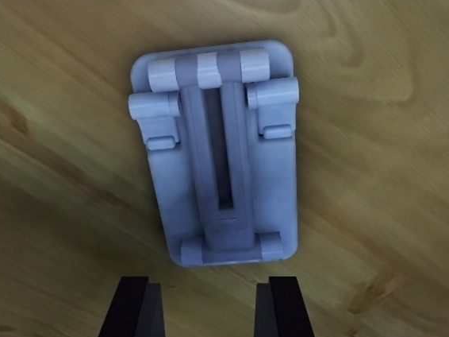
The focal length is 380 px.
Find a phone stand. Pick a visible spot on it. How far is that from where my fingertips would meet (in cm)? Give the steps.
Where the fingertips would meet: pixel (209, 320), depth ≈ 9.6 cm
Phone stand: pixel (208, 124), depth ≈ 15.2 cm
Forward = object depth - fingertip depth = 15.2 - 9.6 = 5.6 cm
Right of the fingertips ≈ -0.2 cm
Down from the fingertips ≈ -5.5 cm
Distance = sqrt(forward^2 + right^2 + down^2) = sqrt(5.6^2 + (-0.2)^2 + (-5.5)^2) = 7.9 cm
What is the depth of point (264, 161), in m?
0.163
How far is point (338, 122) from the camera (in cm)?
17.1
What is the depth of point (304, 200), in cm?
19.1
